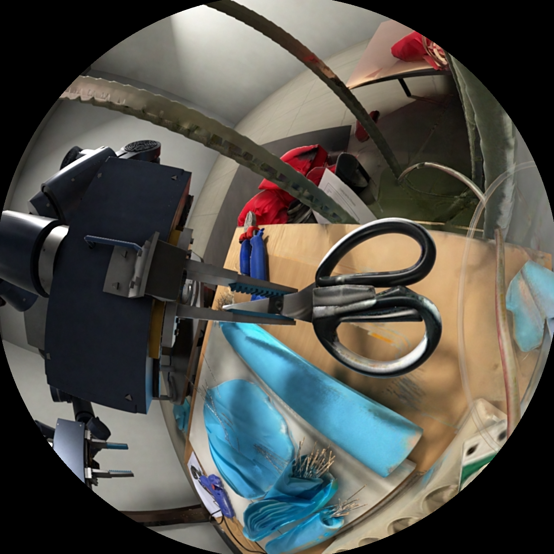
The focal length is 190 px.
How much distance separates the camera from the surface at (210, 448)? The surface at (210, 448) sits about 23.3 cm away.
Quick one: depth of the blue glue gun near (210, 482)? About 21.8 cm from the camera.
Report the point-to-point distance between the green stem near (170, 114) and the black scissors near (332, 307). That's roughly 18.1 cm.
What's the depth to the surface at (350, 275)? It's roughly 10.2 cm from the lens.
